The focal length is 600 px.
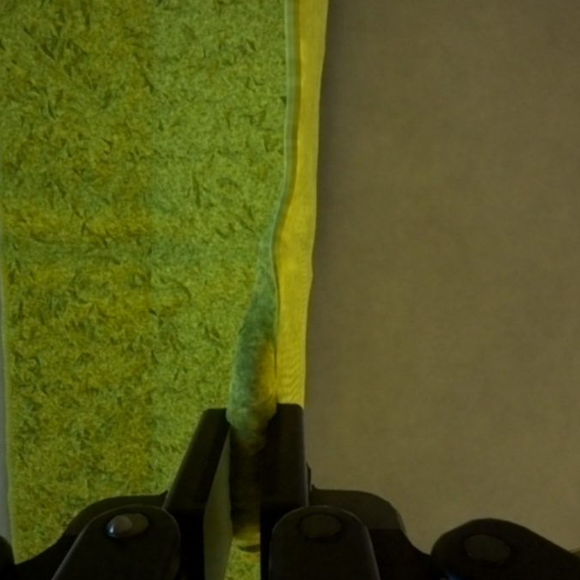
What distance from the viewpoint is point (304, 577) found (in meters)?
0.063

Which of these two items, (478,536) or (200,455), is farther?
(200,455)

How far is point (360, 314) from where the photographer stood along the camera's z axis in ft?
1.011

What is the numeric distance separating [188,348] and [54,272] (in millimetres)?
76

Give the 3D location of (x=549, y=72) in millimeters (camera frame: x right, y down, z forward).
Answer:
(122, -102, 281)

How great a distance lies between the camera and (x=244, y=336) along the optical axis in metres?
0.112

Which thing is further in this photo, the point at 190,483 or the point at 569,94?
the point at 569,94

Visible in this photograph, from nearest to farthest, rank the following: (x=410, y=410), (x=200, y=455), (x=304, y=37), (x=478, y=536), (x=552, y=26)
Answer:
(x=478, y=536)
(x=200, y=455)
(x=304, y=37)
(x=552, y=26)
(x=410, y=410)

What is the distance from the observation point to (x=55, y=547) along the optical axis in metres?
0.077

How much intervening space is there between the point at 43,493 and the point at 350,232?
0.216 m

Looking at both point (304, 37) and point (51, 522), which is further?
point (51, 522)

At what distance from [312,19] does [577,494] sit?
0.282 meters

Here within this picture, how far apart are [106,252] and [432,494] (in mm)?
215

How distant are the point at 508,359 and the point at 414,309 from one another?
57 millimetres

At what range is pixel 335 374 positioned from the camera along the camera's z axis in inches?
12.43

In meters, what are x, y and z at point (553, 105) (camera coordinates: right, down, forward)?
(0.125, -0.088, 0.285)

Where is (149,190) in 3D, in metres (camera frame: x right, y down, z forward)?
(-0.068, -0.048, 0.292)

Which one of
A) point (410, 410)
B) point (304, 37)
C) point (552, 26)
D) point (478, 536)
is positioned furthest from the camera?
point (410, 410)

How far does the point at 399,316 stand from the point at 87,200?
164mm

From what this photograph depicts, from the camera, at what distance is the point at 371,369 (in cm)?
31.5

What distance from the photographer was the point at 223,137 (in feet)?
0.902

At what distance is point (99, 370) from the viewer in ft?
1.024

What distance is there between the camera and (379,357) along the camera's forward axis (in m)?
0.313
